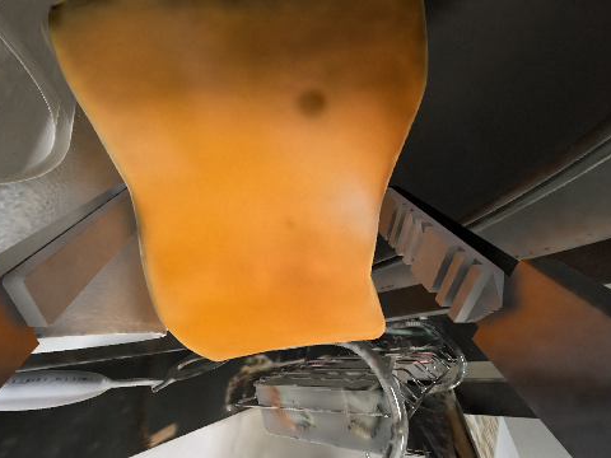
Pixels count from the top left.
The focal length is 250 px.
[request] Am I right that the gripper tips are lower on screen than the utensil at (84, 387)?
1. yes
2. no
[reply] 2
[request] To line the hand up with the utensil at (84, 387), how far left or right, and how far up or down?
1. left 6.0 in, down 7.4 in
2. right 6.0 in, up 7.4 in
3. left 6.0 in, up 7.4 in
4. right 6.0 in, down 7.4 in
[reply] 1
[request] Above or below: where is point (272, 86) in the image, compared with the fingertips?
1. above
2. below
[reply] 1
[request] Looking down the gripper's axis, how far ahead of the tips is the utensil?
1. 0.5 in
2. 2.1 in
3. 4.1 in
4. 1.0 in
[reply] 2
